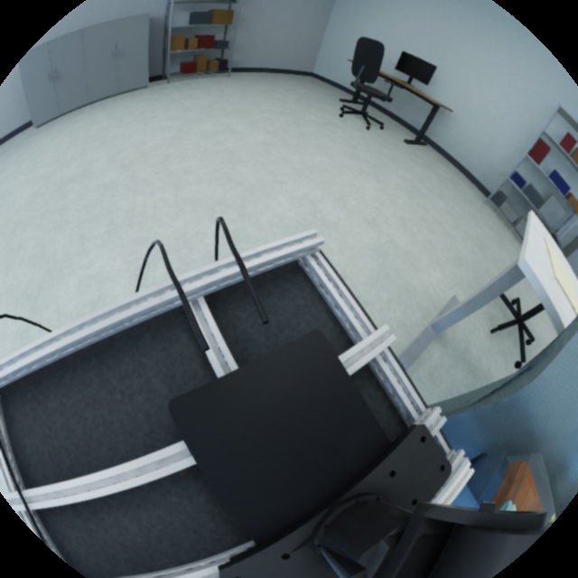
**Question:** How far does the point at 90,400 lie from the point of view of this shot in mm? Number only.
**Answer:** 161

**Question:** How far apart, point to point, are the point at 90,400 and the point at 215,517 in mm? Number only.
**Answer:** 157

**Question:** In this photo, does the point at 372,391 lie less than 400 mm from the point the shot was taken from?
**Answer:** Yep

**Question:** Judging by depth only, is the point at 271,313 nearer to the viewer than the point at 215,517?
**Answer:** Nope

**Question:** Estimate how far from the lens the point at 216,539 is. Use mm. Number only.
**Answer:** 125

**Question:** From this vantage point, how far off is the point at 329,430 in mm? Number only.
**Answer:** 157

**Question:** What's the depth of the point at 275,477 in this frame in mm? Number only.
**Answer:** 132

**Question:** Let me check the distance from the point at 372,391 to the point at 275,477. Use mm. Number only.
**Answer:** 138

